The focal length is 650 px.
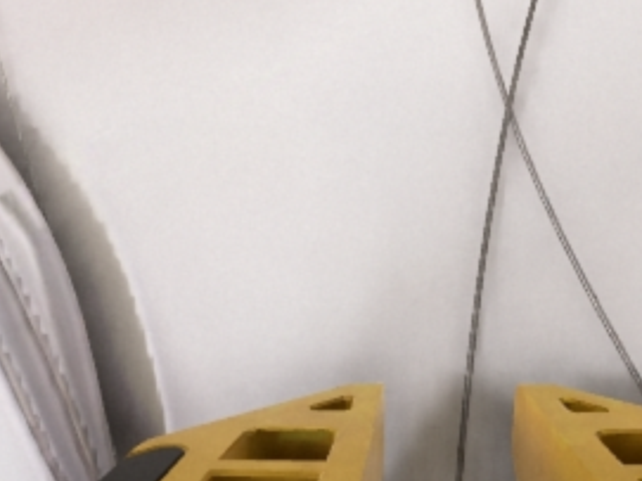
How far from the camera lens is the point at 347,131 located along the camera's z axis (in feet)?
0.412

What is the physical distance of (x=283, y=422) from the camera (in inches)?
3.17

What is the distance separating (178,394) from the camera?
0.388 ft

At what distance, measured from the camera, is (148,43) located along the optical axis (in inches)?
5.35

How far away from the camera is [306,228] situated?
122 millimetres

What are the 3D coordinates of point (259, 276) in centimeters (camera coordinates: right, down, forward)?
(-1.1, 0.6, 12.1)

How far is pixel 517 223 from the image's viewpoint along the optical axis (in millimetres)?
117

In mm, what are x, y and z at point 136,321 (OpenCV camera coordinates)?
(-32, 14, 123)

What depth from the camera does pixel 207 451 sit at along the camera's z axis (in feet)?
0.237

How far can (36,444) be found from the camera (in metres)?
0.107

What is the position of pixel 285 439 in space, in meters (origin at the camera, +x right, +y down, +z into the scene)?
(-0.004, 0.024, 0.080)

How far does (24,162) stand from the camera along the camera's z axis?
0.133m
